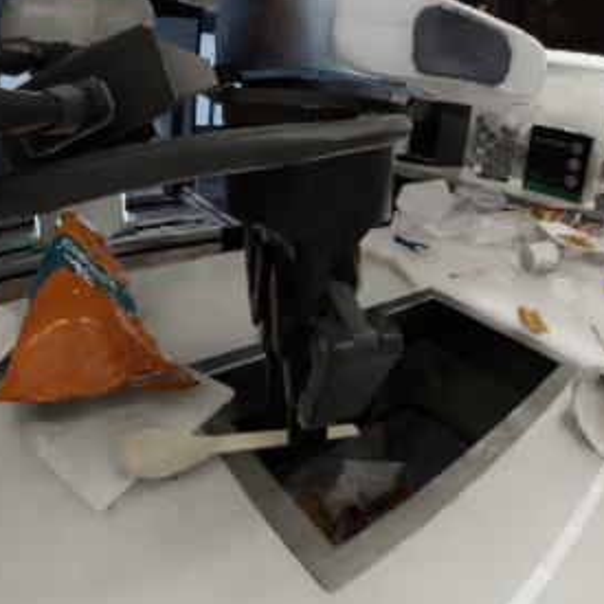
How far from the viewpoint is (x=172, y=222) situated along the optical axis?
700 mm

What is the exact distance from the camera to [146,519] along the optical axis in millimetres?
164

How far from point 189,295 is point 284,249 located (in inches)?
9.29

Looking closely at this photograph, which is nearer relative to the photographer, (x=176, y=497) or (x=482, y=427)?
(x=176, y=497)

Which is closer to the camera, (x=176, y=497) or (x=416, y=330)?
(x=176, y=497)

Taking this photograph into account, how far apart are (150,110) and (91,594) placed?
183 mm

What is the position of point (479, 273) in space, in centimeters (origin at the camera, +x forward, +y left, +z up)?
(47.1, -22.7, 3.7)

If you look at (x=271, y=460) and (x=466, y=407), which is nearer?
(x=466, y=407)

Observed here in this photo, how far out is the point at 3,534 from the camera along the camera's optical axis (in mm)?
137

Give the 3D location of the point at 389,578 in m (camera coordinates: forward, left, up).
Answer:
(0.140, -0.034, -0.121)

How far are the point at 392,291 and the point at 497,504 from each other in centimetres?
26.6

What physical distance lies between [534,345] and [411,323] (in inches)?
5.00

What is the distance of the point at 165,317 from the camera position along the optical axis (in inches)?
13.45

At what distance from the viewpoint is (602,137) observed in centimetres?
129.1

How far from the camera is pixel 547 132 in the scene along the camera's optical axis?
1215mm

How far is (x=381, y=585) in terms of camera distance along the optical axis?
0.452 feet

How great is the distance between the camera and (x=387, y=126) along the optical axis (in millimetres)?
63
